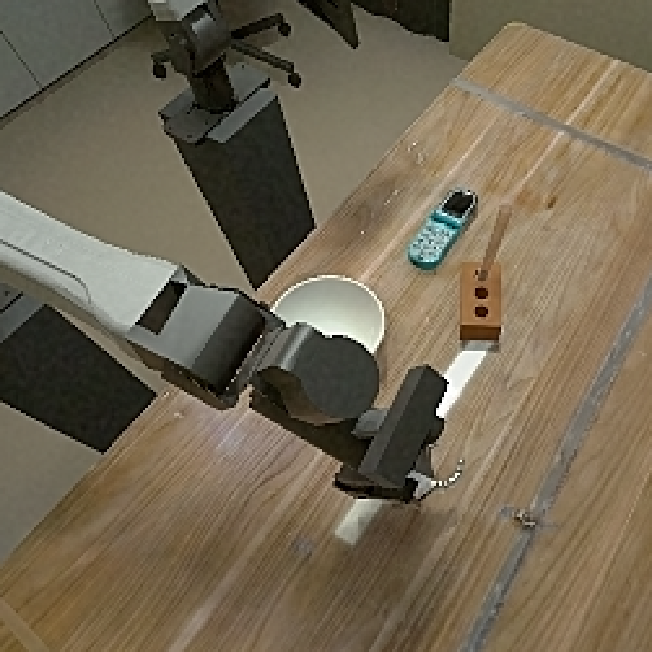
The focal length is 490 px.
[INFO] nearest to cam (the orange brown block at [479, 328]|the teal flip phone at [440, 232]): the orange brown block
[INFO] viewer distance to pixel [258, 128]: 96.7 cm
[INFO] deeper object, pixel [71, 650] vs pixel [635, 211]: pixel [635, 211]
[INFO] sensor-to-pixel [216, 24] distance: 86.1 cm
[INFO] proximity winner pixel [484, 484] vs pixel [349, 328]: pixel [484, 484]
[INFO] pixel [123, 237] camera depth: 212.7 cm
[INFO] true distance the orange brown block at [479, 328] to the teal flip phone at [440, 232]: 17.5 cm
